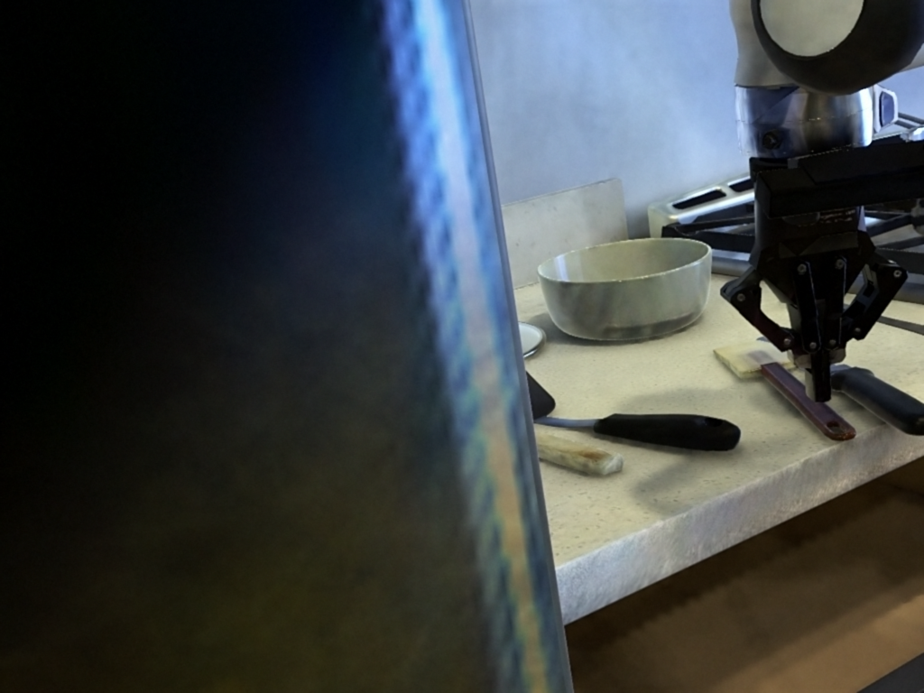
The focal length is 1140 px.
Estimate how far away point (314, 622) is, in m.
0.36
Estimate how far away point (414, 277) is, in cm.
37.5
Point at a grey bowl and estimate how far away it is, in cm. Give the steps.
Pixel: (620, 295)
Endpoints: (544, 300), (710, 279)
Apparent span = √((710 − 544)² + (300 − 279)²) = 167 px
Physical span ≈ 16.7 cm
Depth = focal length × physical span ÷ apparent span = 1140 × 16.7 ÷ 167 = 114.0 cm
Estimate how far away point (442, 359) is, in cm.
38.6
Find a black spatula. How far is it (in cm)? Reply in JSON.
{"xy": [709, 432], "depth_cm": 80.7}
